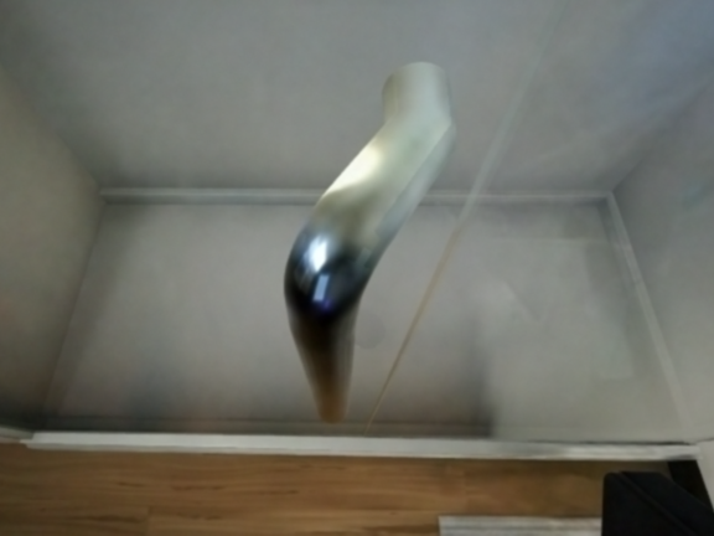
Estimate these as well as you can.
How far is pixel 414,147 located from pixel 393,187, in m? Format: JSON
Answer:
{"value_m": 0.013}
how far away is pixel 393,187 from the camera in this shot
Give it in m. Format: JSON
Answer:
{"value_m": 0.092}
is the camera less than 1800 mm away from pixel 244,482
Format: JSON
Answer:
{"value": true}
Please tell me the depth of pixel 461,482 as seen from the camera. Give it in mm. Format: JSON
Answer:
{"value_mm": 1069}
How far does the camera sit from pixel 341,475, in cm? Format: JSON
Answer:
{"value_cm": 106.3}
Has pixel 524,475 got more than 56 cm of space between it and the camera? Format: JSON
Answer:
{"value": true}
